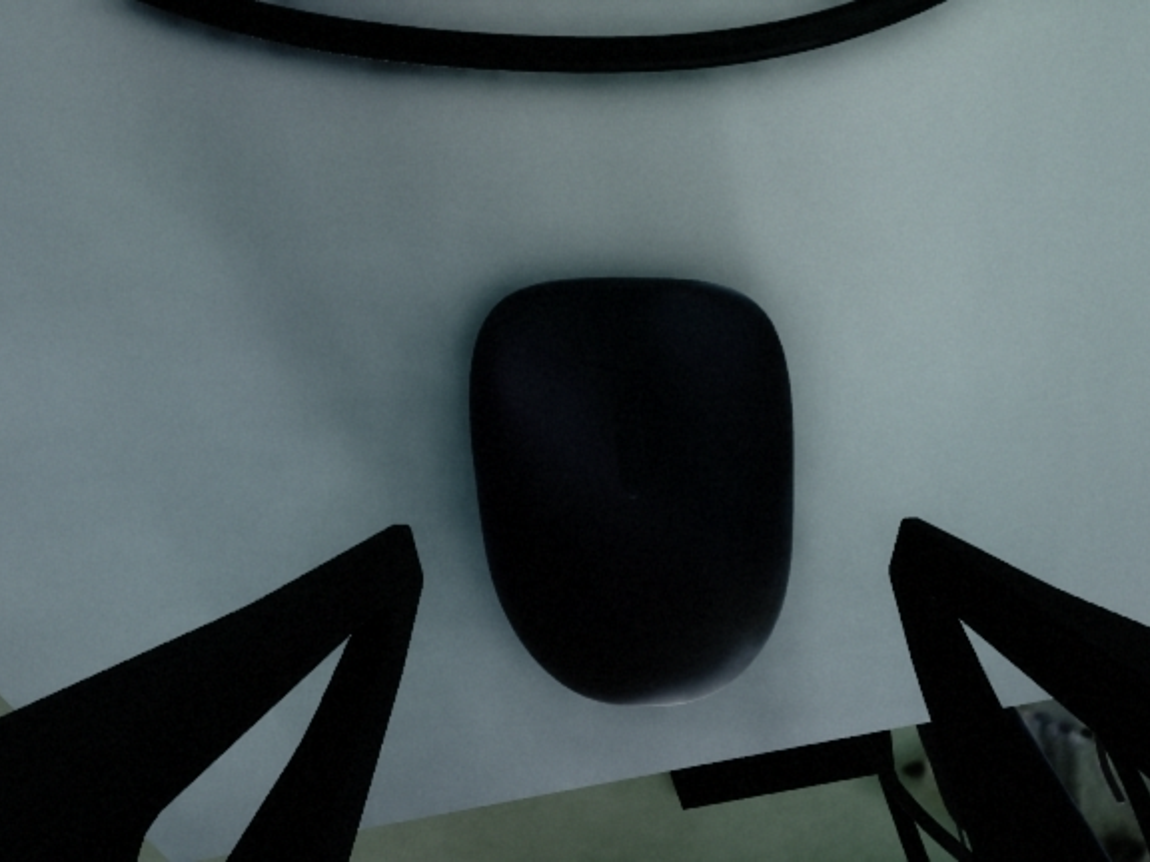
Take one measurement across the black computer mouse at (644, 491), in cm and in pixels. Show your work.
Physical span ~ 6.5 cm
Opposite edges: (477, 491), (794, 491)
Span in the image = 794 - 477 = 317 px
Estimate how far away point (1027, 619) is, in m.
0.078
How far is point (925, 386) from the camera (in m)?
0.140
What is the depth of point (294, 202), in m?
0.117
